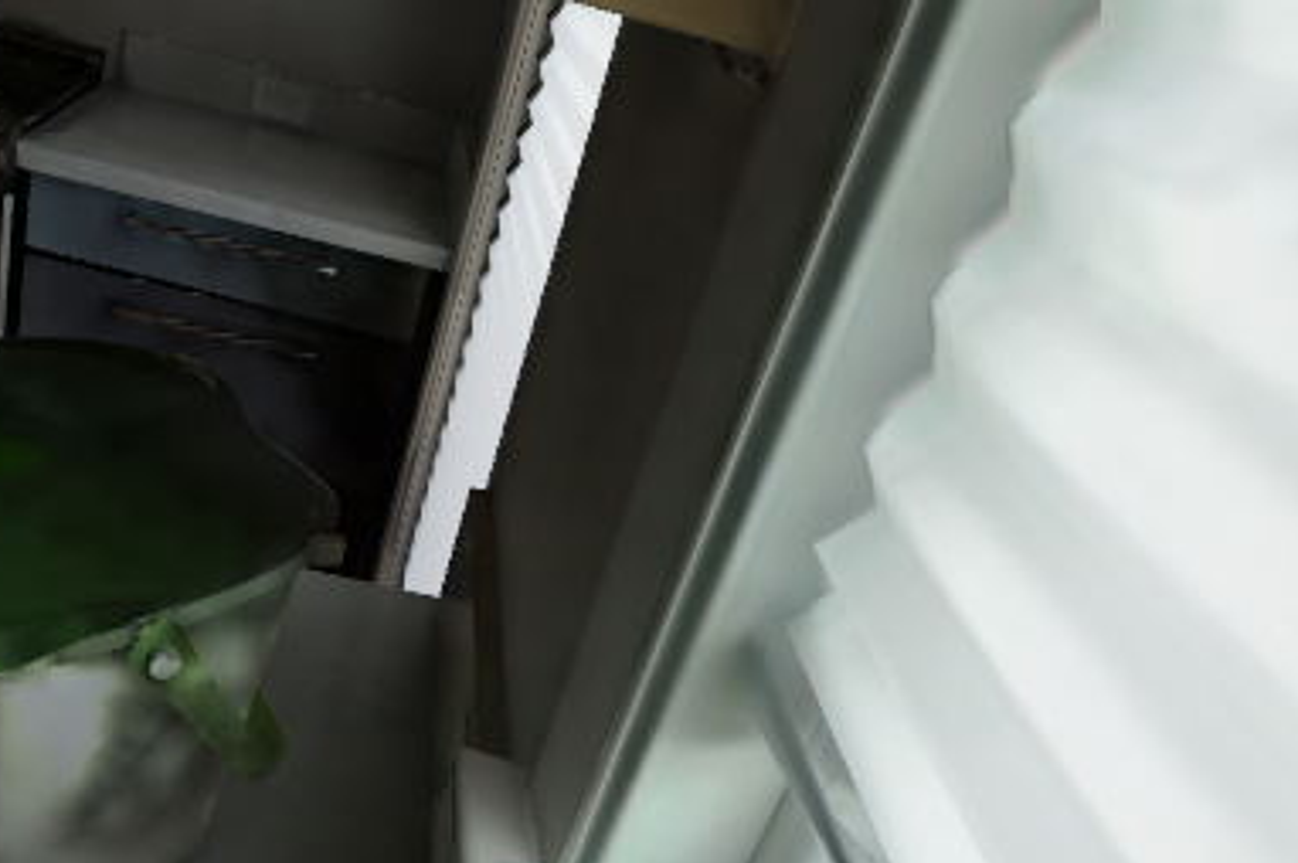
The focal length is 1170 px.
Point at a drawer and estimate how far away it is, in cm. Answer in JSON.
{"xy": [219, 249], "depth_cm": 194.6}
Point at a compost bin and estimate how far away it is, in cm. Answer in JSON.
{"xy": [110, 565], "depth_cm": 52.1}
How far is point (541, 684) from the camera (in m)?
0.615
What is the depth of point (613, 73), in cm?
79.9
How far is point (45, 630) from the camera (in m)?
0.476
